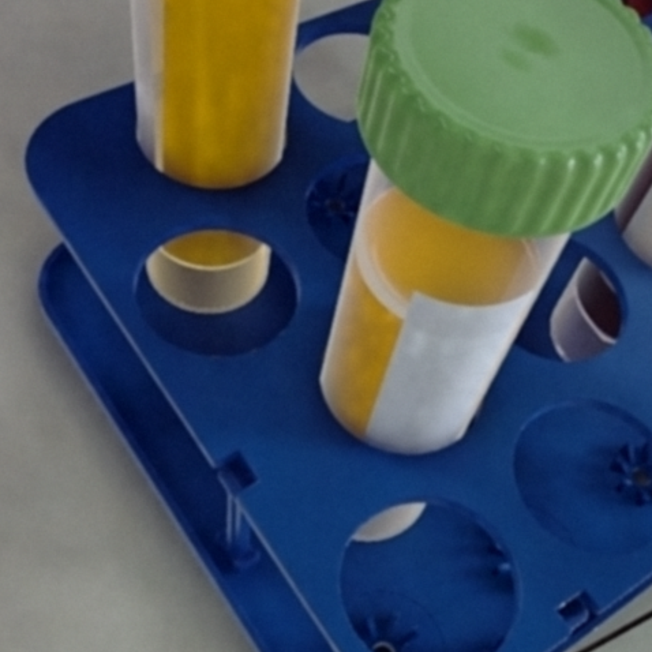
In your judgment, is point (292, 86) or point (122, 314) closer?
point (122, 314)

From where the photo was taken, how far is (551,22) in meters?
0.113

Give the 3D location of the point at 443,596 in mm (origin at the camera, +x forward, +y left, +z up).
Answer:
(197, -23, -54)

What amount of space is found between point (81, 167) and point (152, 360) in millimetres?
43

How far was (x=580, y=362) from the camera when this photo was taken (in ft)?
0.585

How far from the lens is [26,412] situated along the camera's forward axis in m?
0.211

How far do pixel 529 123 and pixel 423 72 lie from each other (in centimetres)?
1.2

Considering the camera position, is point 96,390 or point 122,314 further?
point 96,390

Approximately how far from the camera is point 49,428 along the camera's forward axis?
0.210 metres

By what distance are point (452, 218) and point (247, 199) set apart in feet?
0.278

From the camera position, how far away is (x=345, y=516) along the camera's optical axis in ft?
0.517

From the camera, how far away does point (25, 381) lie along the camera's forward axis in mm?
215

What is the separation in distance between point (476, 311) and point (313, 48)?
168 millimetres

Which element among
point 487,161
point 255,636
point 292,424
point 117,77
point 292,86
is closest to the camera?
point 487,161

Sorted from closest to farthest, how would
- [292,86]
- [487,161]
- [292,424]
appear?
[487,161] < [292,424] < [292,86]

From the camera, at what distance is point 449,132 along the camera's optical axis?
0.102 meters

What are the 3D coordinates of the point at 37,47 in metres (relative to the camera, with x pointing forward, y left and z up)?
(0.266, 0.074, 0.072)

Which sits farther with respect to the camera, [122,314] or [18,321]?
[18,321]

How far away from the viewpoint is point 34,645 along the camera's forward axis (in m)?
0.186

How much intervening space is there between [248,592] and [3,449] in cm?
5.8

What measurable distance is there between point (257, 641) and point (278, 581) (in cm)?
1.4

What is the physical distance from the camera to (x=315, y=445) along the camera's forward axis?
0.536 feet

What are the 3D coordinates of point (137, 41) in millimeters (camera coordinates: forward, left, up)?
(170, 31, 47)
